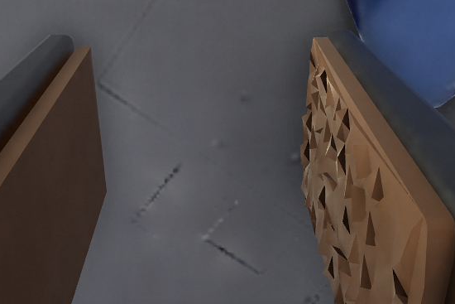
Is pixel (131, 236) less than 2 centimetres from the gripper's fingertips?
no
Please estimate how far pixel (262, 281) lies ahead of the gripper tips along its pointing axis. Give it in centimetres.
1.7 centimetres
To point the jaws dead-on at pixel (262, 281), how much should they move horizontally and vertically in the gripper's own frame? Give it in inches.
0.5 inches right; 1.8 inches down
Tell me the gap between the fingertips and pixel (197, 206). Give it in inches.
1.3 inches
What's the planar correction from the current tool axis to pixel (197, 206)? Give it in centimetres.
0.1 centimetres left; 2.7 centimetres down
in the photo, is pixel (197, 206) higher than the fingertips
no
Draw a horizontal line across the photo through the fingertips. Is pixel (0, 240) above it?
no
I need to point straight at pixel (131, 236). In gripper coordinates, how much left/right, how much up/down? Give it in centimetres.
1.5 centimetres left; 3.5 centimetres down
